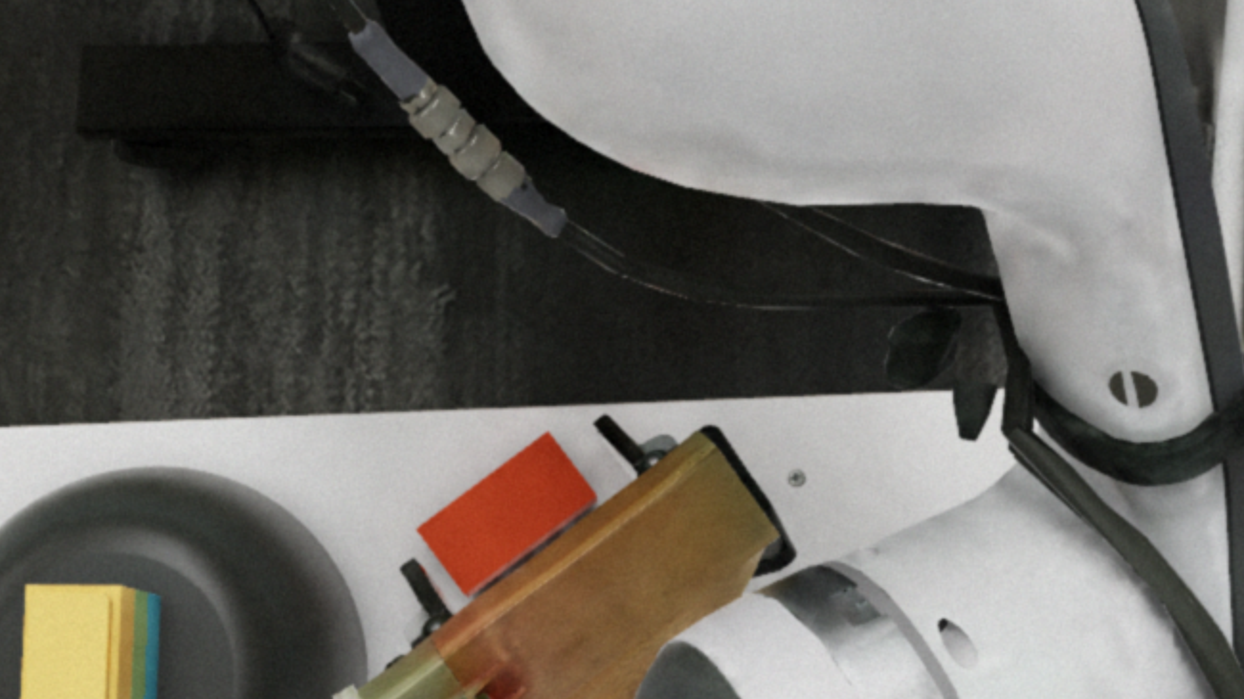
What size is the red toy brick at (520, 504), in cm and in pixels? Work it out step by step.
True size ≈ 6.4 cm
Edges: (442, 563), (573, 464)
Size in pixels = √((573 - 442)² + (563 - 464)²) = 164 px
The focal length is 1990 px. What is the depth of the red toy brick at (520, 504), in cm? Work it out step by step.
Distance = focal length · true size / size in pixels = 1990 · 6.4 / 164 = 77.7 cm
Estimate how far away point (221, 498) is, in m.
0.755
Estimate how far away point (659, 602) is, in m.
0.593
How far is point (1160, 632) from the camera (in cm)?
48.5
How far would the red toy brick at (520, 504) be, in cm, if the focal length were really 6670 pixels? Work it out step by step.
Distance = focal length · true size / size in pixels = 6670 · 6.4 / 164 = 260.3 cm
